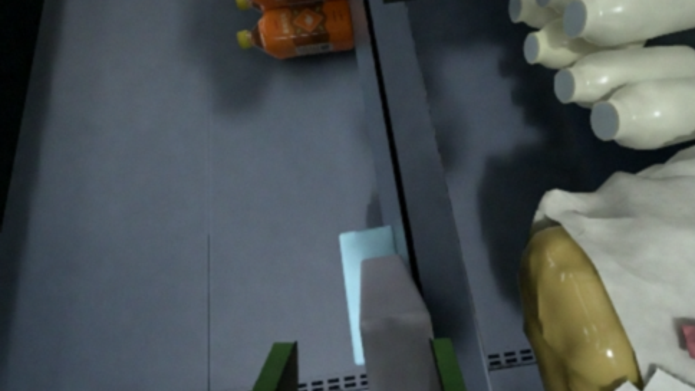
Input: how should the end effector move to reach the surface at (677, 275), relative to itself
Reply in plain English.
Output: Using the gripper's own axes, the move from the fingertips to the surface at (677, 275) is 20.5 cm to the right, 0.9 cm up and 8.8 cm forward.
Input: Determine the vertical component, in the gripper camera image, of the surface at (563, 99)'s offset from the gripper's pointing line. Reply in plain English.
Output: Seen from the wrist camera, the surface at (563, 99) sits off the gripper axis vertically, at 16.0 cm up.
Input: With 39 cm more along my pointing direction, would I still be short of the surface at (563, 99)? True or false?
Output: false
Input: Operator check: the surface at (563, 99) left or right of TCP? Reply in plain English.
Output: The surface at (563, 99) is positioned to the gripper's right.
